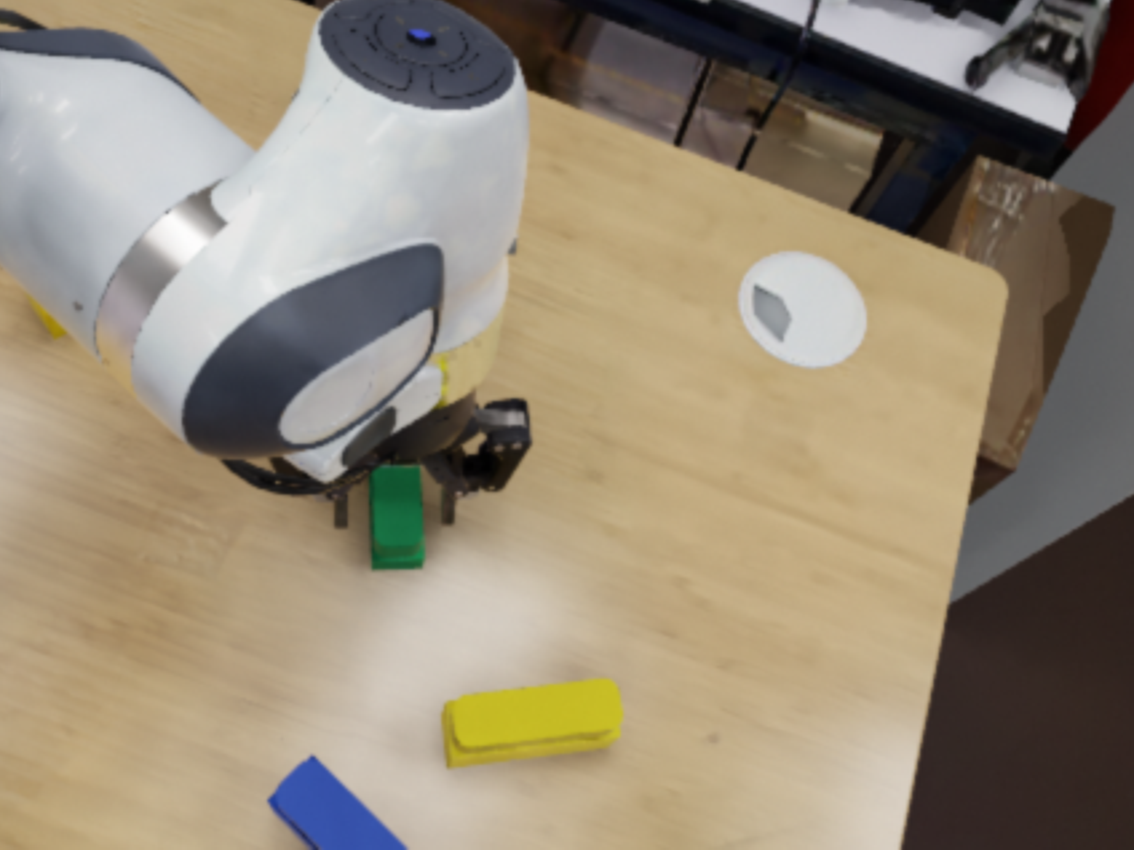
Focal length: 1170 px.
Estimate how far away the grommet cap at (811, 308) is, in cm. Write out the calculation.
True span ~ 9.0 cm
Edge pixels: (743, 308), (863, 308)
Apparent span = 863 - 743 = 120 px
Depth = focal length * true span / apparent span = 1170 * 9.0 / 120 = 87.8 cm
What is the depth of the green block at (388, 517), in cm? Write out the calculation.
True span ~ 3.0 cm
Edge pixels: (369, 519), (422, 516)
Apparent span = sqrt((422 - 369)**2 + (519 - 516)**2) = 53 px
Depth = focal length * true span / apparent span = 1170 * 3.0 / 53 = 66.2 cm
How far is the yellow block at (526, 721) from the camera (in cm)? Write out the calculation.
True span ~ 9.8 cm
Edge pixels: (444, 733), (623, 709)
Apparent span = sqrt((623 - 444)**2 + (733 - 709)**2) = 181 px
Depth = focal length * true span / apparent span = 1170 * 9.8 / 181 = 63.3 cm
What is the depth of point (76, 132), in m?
0.399
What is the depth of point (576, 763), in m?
0.677
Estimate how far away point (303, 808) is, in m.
0.570
